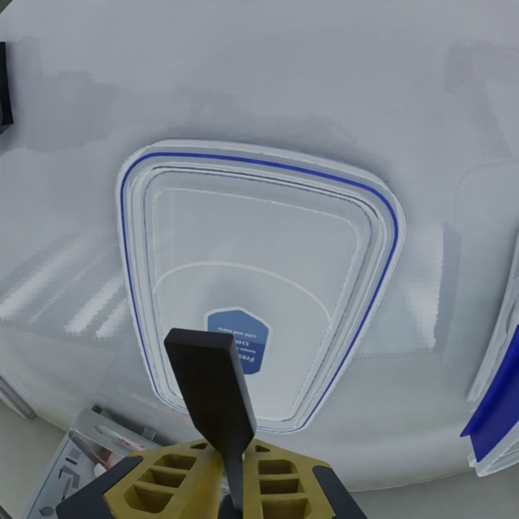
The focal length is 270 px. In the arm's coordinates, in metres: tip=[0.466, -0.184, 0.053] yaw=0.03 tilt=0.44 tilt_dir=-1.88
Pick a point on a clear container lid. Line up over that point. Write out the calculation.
Clear container lid: at (288, 305)
Where the gripper would land: (257, 347)
Gap right in the picture: about 0.014 m
Gap up in the picture: about 0.032 m
Picture right, in the arm's axes = (cos(yaw), sin(yaw)) = (cos(0.03), sin(0.03)) = (1.000, 0.030)
Picture up, in the arm's axes = (-sin(yaw), cos(yaw)) = (-0.030, 1.000)
Move = gap right * picture right + gap up * picture up = 0.014 * (1.000, 0.030) + 0.032 * (-0.030, 1.000) = (0.013, 0.032) m
Goal = tip + move = (0.466, -0.184) + (0.013, 0.032) = (0.479, -0.152) m
Length of the move = sqrt(0.013^2 + 0.032^2) = 0.035 m
Already lined up (within 0.02 m)? 0.035 >= 0.02, so no
